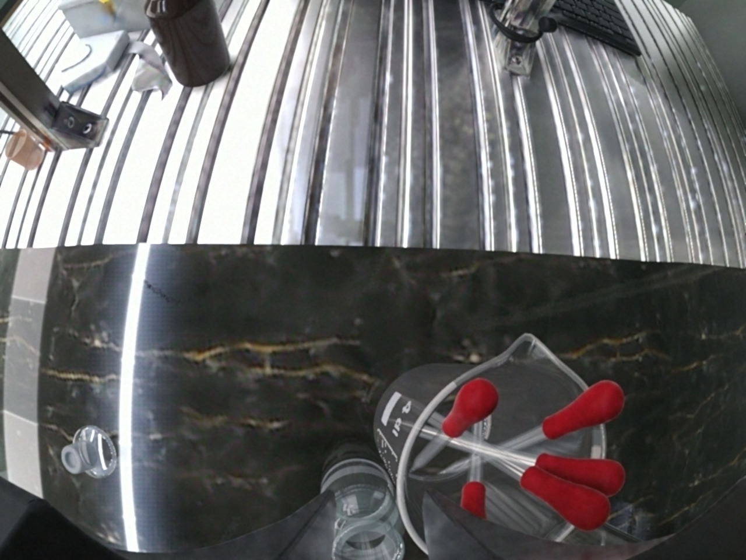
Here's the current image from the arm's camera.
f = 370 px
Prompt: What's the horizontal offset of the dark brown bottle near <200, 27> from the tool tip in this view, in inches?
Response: It's 4.8 in to the left.

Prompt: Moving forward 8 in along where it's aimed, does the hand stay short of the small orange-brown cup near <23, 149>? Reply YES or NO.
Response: NO

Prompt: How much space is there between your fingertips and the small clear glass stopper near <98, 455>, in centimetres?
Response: That's about 20.3 cm.

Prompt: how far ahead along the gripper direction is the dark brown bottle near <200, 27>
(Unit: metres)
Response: The dark brown bottle near <200, 27>: 0.172 m.

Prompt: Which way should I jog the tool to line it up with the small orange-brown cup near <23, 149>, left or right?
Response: Left for the small orange-brown cup near <23, 149>.

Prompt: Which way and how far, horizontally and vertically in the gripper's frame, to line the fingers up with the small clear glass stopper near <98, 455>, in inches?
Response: You'd move 7.3 in to the left and 2.6 in down.

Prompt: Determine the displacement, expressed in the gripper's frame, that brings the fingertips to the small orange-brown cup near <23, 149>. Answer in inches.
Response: Measured from the fingertips in gripper coordinates, the small orange-brown cup near <23, 149> lies 11.5 in to the left, 5.4 in up and 5.8 in forward.

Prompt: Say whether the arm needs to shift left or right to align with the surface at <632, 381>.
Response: Confirmed: right.

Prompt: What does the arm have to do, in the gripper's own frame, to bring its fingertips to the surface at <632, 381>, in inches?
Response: Using the gripper's own axes, the move from the fingertips to the surface at <632, 381> is 8.1 in to the right, 2.2 in down and 4.6 in forward.

